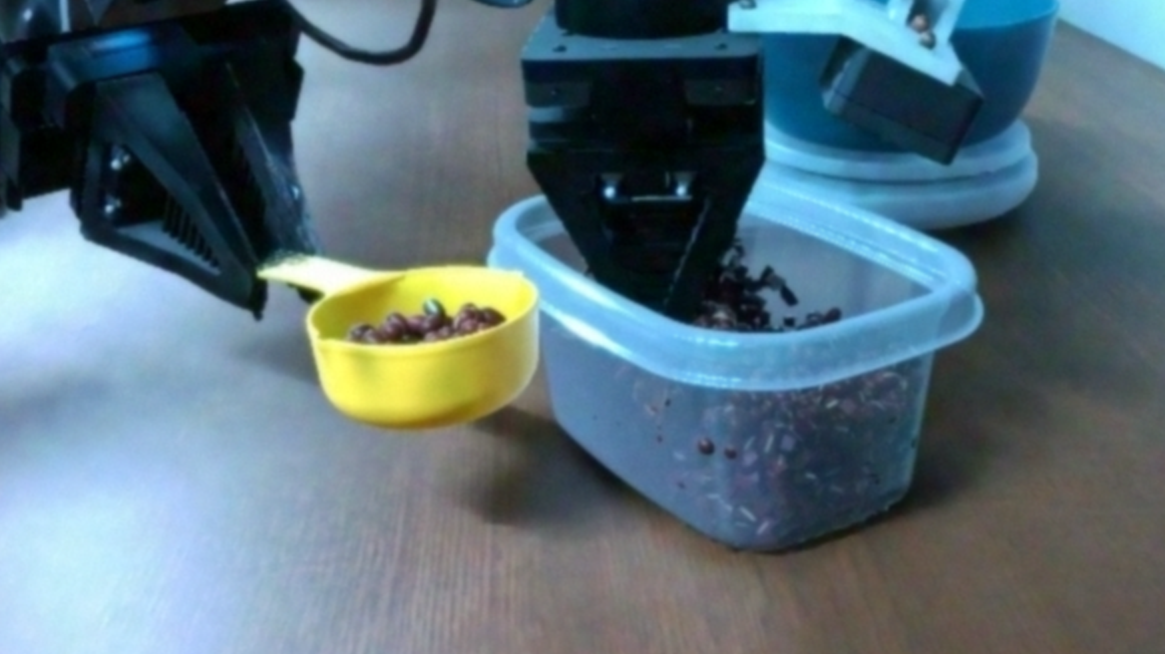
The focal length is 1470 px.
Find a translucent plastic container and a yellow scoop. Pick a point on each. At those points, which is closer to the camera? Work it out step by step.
Translucent plastic container: pixel (585, 359), depth ~ 46.0 cm
Yellow scoop: pixel (360, 375), depth ~ 39.2 cm
Compare the depths: 39.2 < 46.0
Closer to the camera: yellow scoop
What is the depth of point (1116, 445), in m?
0.500
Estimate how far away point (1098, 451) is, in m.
0.496
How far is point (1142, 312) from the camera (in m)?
0.616
